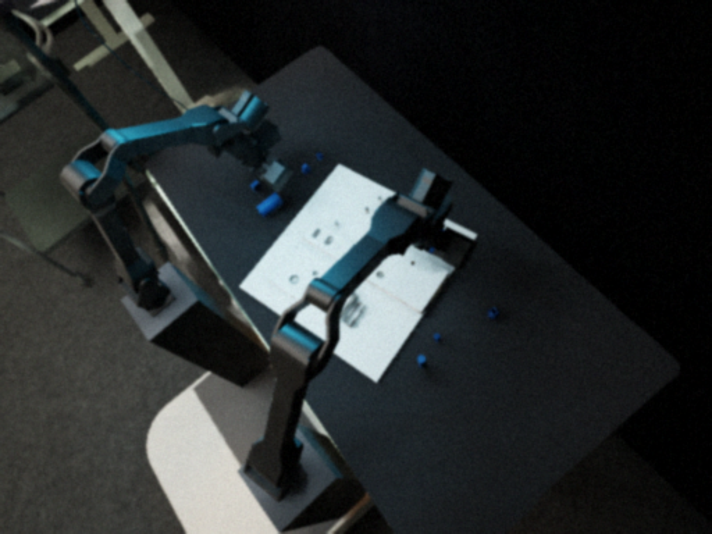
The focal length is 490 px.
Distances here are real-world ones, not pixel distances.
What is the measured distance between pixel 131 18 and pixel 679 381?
229.2 centimetres

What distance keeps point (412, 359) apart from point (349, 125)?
626 millimetres

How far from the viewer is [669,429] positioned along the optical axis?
148.5 cm

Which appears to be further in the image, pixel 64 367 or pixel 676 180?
pixel 64 367

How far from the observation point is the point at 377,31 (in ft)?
5.715

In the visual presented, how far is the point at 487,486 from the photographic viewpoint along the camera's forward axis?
0.858 meters

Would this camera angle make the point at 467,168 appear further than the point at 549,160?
Yes

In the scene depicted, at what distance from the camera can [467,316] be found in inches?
38.96

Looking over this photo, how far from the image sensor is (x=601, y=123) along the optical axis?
118.6 centimetres

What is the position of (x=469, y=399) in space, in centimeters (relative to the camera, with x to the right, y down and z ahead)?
(21.5, 25.2, 92.2)

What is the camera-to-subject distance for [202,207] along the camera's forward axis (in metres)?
1.221

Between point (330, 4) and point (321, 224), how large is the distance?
119.3 cm

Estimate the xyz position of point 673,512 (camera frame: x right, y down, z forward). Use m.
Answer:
(0.981, 0.758, 1.503)

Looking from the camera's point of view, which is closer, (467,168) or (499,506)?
(499,506)

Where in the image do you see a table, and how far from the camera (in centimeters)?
(141,39), 198.6 centimeters

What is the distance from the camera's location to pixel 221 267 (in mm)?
1138

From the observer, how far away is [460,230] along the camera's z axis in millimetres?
1065

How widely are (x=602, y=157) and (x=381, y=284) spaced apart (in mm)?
701
